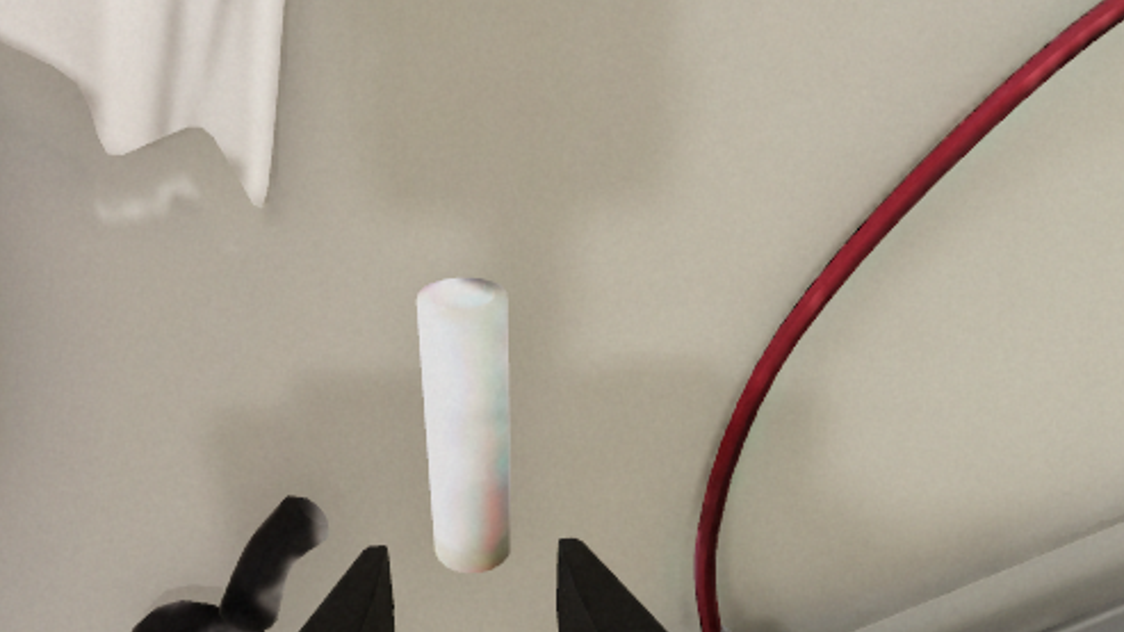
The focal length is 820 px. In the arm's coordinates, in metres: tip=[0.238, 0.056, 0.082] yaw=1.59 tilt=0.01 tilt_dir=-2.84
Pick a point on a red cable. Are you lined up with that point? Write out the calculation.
Red cable: pixel (714, 505)
Going straight down, the gripper lands at: (470, 491)
Error right in the image ~ 0.044 m
Error up in the image ~ -0.012 m
Image right, in the arm's axes = (cos(yaw), sin(yaw)) = (cos(1.59), sin(1.59)) = (-0.019, 1.000)
Image up, in the arm's axes = (-sin(yaw), cos(yaw)) = (-1.000, -0.019)
Move = error right * image right + error up * image up = 0.044 * (-0.019, 1.000) + (-0.012) * (-1.000, -0.019) = (0.011, 0.044) m
New position = tip + move = (0.238, 0.056) + (0.011, 0.044) = (0.249, 0.100) m
Distance to move = sqrt(0.011**2 + 0.044**2) = 0.045 m
Lined up (within 0.02 m)? 0.045 >= 0.02, so no
